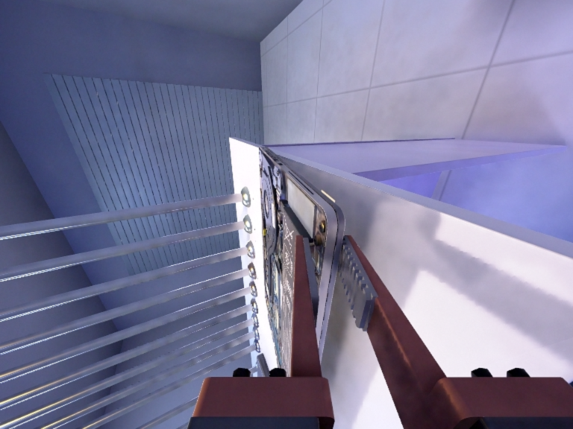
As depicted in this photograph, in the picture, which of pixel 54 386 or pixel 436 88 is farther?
pixel 436 88

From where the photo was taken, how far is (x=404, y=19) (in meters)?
1.01

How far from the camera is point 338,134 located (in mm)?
1585

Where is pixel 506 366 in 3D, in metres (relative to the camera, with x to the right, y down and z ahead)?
(0.103, 0.071, 0.090)

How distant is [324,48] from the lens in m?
1.54

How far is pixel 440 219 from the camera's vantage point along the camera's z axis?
0.10 meters

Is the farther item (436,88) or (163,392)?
(436,88)

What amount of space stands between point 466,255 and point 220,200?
0.42 metres

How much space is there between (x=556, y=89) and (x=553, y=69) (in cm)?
6.8

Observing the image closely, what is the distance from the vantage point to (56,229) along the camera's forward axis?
32.9cm

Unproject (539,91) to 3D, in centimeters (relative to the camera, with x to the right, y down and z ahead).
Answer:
(88.8, -43.4, 67.8)

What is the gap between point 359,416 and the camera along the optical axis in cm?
20.9

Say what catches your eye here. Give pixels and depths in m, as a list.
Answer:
- metal bars (34, 393): 0.422 m

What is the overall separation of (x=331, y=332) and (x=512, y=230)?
0.20m

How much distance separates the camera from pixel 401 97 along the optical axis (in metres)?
1.09

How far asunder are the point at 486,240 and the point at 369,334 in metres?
0.07

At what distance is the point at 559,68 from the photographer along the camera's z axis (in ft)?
2.08

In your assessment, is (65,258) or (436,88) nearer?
(65,258)
